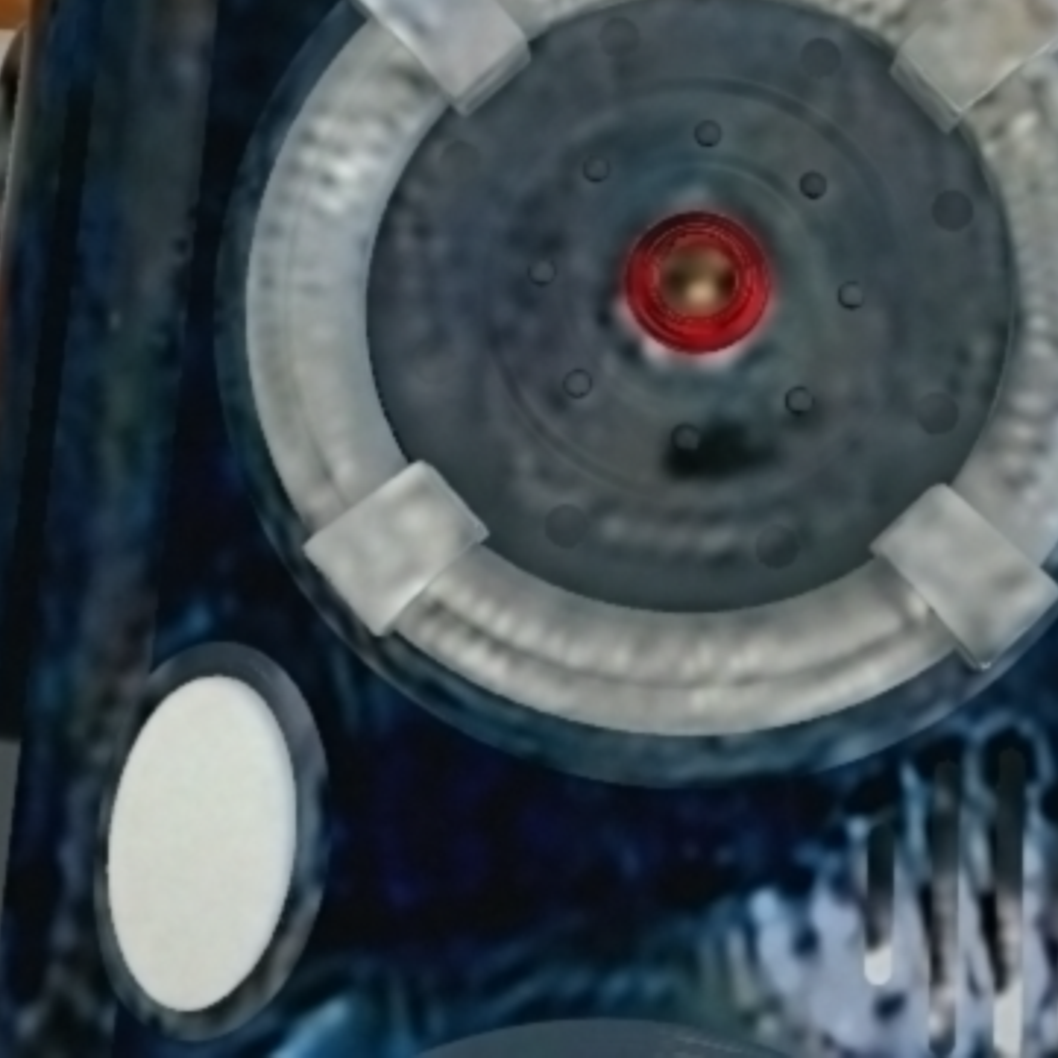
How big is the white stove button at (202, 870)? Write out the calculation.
Real size ≈ 2.8 cm
Edge pixels: (202, 680), (202, 1008)
Size in pixels = 1008 - 680 = 328 px
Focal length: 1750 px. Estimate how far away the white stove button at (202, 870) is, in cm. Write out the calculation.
Distance from the camera = focal length × real size / size in pixels = 1750 × 2.8 / 328 = 14.9 cm
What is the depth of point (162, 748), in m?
0.16
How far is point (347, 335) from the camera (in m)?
0.16
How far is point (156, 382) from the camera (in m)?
0.17
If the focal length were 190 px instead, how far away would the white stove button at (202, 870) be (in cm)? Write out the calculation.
Distance from the camera = focal length × real size / size in pixels = 190 × 2.8 / 328 = 1.6 cm
